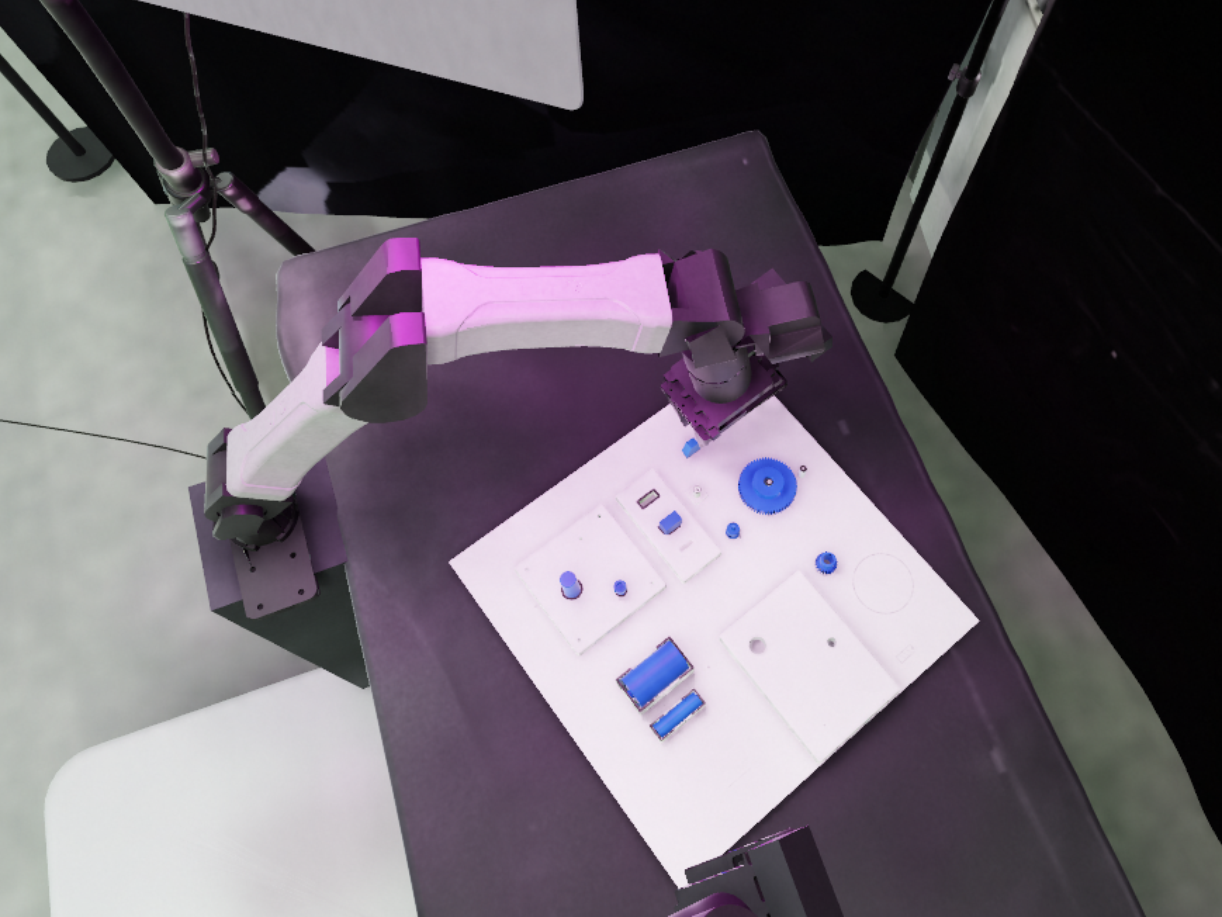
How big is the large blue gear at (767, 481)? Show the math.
True span ≈ 6.4 cm
Edges: (767, 457), (767, 516)
Span in pixels = 516 - 457 = 59 px
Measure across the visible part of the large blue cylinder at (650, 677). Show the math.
True span ≈ 6.0 cm
Edges: (630, 694), (680, 653)
Span in pixels = √((680 - 630)² + (694 - 653)²) = 65 px
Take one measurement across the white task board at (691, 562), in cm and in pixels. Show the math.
True span ≈ 38.2 cm
Edges: (609, 447), (830, 756)
Span in pixels = √((830 - 609)² + (756 - 447)²) = 380 px
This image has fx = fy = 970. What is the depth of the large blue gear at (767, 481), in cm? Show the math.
Depth = focal length · true span / span in pixels = 970 · 6.4 / 59 = 105.2 cm
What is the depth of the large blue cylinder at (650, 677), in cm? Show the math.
Depth = focal length · true span / span in pixels = 970 · 6.0 / 65 = 89.5 cm
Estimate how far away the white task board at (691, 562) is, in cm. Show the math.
Depth = focal length · true span / span in pixels = 970 · 38.2 / 380 = 97.5 cm
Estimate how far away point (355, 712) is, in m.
1.421
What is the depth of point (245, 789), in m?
1.370
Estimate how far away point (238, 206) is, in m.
1.127
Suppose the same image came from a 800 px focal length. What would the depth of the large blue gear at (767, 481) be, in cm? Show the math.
Depth = focal length · true span / span in pixels = 800 · 6.4 / 59 = 86.8 cm
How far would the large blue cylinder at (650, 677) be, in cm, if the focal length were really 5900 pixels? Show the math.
Depth = focal length · true span / span in pixels = 5900 · 6.0 / 65 = 544.6 cm
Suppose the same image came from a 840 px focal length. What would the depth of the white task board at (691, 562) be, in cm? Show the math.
Depth = focal length · true span / span in pixels = 840 · 38.2 / 380 = 84.4 cm
